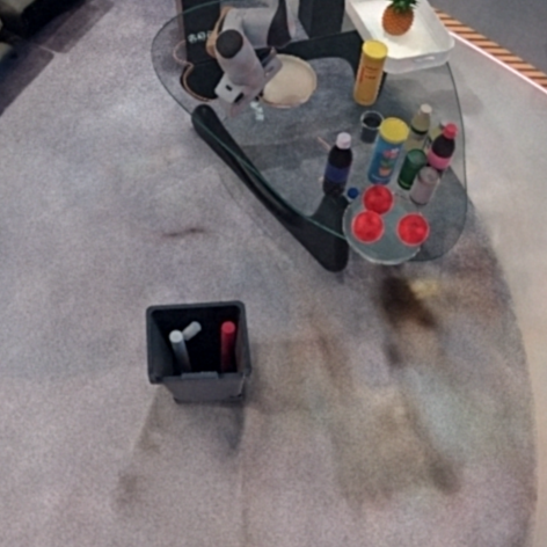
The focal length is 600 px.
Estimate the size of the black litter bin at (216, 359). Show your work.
Physical size ≈ 23.9 cm
Edges: (147, 355), (249, 349)
Size in pixels = √((249 − 147)² + (355 − 349)²) = 102 px
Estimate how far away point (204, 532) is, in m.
1.428
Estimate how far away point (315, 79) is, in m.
1.653
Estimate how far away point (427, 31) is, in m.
1.861
